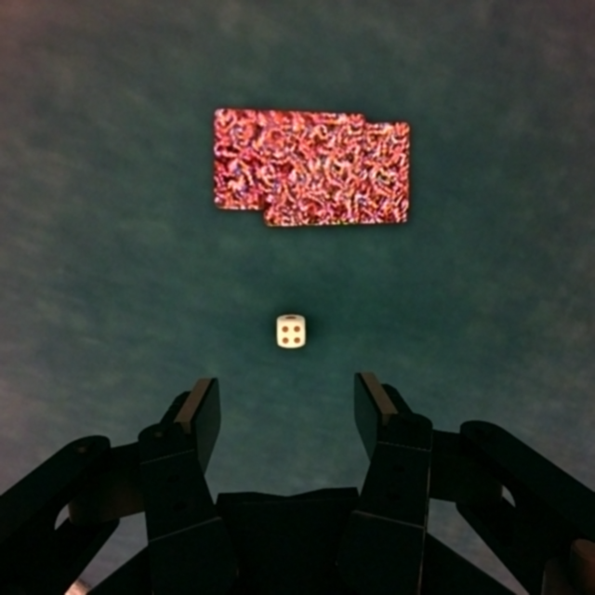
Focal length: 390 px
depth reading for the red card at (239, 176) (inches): 9.0
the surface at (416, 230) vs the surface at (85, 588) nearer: surface at (416, 230)
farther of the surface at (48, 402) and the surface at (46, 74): surface at (48, 402)
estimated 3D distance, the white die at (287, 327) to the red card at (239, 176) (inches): 3.7
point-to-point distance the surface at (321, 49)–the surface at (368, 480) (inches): 8.9
